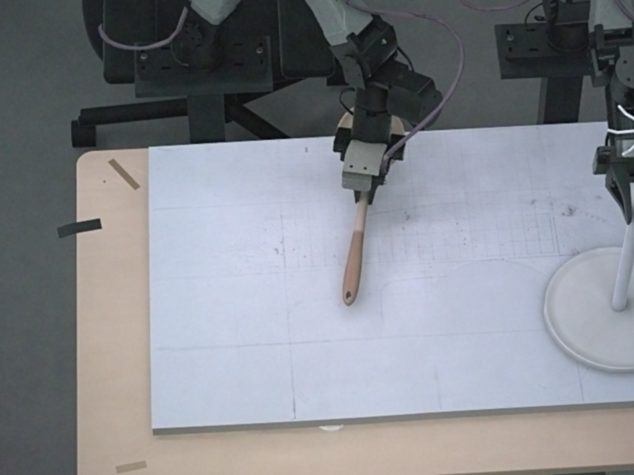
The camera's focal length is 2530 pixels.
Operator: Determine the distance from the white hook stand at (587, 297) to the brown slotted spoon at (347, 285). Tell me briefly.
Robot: Close to 0.34 metres.
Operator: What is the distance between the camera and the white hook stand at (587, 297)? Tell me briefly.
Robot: Looks like 3.61 metres.
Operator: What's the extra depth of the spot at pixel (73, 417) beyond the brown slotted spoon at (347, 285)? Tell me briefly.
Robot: Roughly 0.73 metres farther from the camera.
